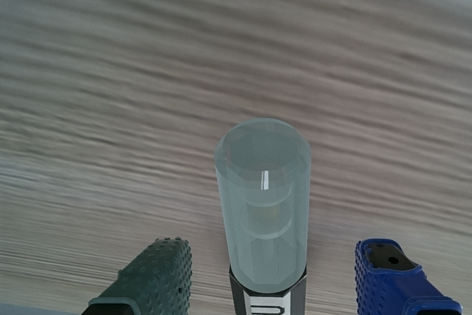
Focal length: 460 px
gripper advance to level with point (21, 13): 2.6 centimeters
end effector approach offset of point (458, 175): 2.8 centimeters
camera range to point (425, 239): 18.0 centimeters
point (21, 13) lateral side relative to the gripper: left
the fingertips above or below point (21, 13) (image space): below
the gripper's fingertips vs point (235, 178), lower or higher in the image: lower
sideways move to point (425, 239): right 5.9 centimeters
